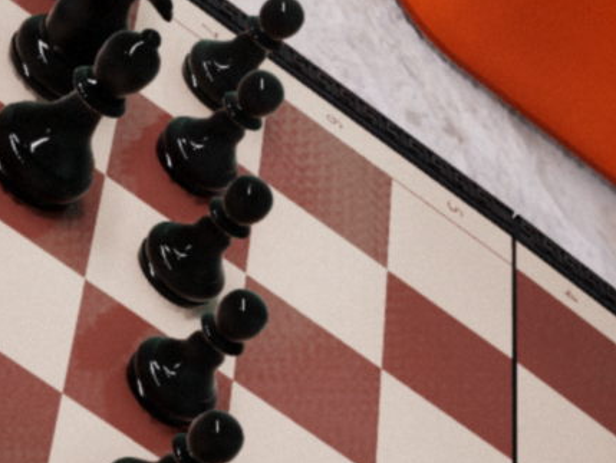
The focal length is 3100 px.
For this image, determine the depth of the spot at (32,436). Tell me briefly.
Roughly 18.4 inches from the viewpoint.
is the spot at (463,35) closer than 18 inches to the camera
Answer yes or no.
No.
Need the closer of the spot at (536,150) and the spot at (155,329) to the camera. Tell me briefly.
That would be the spot at (155,329).
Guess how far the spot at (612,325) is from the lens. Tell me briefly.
Roughly 24.7 inches.
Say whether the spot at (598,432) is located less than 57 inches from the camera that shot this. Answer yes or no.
Yes.
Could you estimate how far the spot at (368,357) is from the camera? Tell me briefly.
About 21.7 inches.
